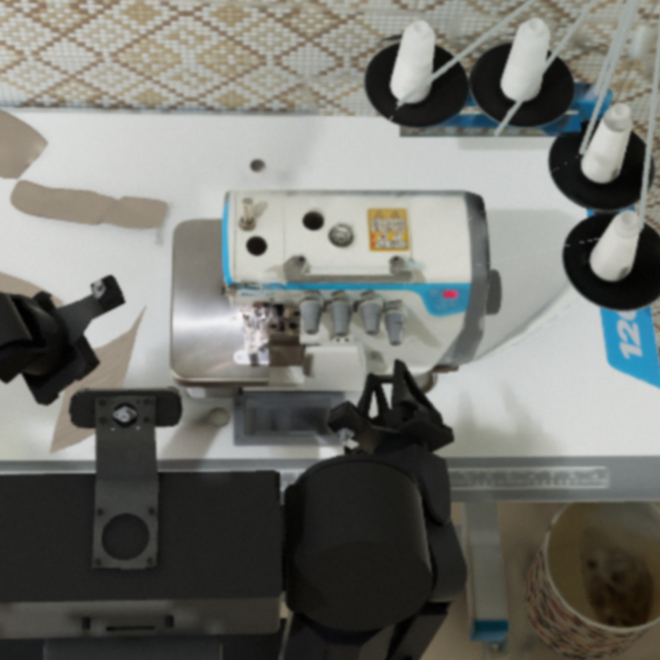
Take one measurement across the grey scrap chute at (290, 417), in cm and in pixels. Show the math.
Real size: about 7.0 cm
Endpoints: (290, 391), (290, 445)
Apparent size = 445 - 391 = 54 px
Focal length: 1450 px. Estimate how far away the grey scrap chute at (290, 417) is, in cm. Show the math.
Depth = focal length * real size / apparent size = 1450 * 7.0 / 54 = 188.0 cm
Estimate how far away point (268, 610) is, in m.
1.223
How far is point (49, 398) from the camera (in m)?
1.452
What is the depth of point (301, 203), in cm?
165.5
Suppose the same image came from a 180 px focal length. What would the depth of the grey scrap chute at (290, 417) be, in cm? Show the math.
Depth = focal length * real size / apparent size = 180 * 7.0 / 54 = 23.3 cm
